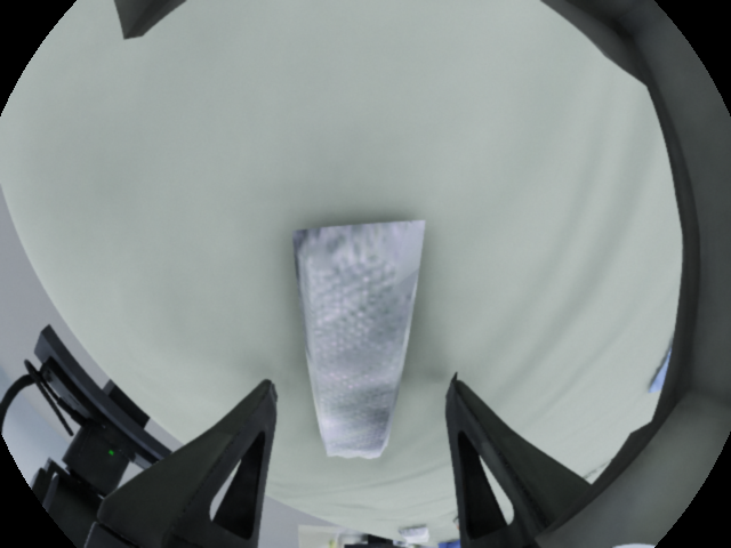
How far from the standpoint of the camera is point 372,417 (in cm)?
9.6

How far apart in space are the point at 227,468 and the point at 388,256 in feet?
0.228

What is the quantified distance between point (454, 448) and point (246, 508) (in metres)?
0.077

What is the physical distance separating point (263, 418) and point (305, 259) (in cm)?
5.7

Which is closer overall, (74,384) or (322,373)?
(322,373)

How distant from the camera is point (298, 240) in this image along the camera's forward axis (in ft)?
0.241

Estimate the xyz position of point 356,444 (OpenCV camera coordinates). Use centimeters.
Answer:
(-0.4, 7.8, 10.8)

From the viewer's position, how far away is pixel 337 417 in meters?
0.096

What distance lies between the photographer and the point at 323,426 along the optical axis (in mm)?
100

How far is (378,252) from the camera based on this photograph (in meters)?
0.065

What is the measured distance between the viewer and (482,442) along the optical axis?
0.206ft

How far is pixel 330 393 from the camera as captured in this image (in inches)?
3.50

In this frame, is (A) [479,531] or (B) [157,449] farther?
(B) [157,449]

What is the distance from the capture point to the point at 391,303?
7.1 centimetres

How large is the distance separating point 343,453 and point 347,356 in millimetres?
71

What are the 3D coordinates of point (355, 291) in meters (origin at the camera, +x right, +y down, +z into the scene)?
(-0.002, 0.004, 0.069)

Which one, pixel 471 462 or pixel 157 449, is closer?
pixel 471 462
